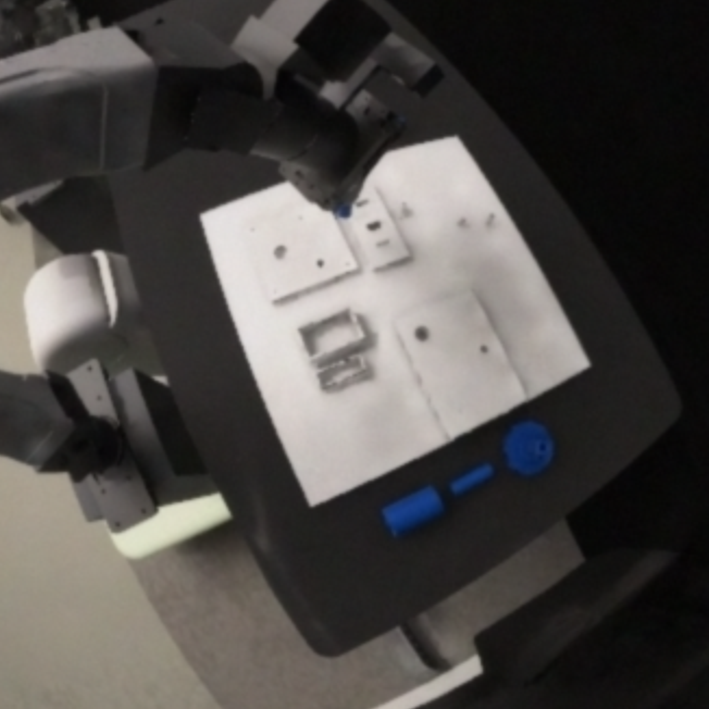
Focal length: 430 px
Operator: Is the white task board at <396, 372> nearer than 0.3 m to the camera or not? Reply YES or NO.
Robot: NO
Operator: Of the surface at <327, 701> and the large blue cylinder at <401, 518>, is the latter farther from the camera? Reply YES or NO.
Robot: NO
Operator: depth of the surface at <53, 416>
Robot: 0.285 m
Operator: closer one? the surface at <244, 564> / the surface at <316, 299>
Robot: the surface at <316, 299>
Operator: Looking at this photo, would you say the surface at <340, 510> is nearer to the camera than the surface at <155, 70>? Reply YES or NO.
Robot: NO
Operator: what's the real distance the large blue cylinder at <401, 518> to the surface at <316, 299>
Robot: 0.261 m
